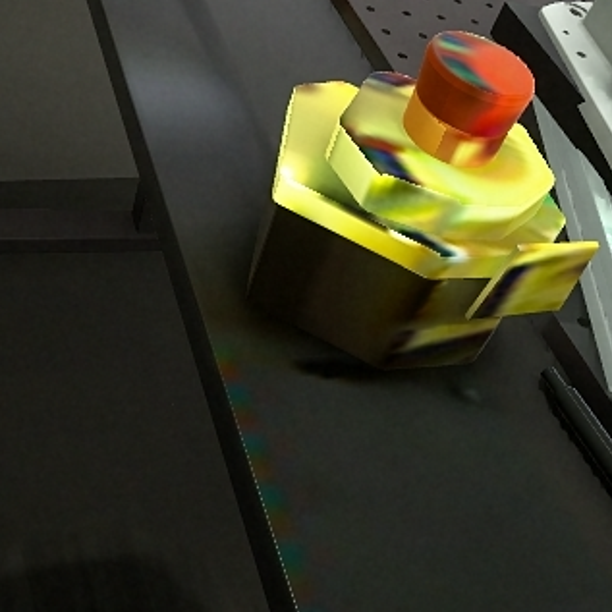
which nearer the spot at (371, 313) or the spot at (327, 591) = spot at (327, 591)
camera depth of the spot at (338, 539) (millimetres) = 285
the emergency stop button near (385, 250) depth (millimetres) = 301
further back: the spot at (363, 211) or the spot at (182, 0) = spot at (182, 0)
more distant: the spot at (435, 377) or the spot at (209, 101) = spot at (209, 101)
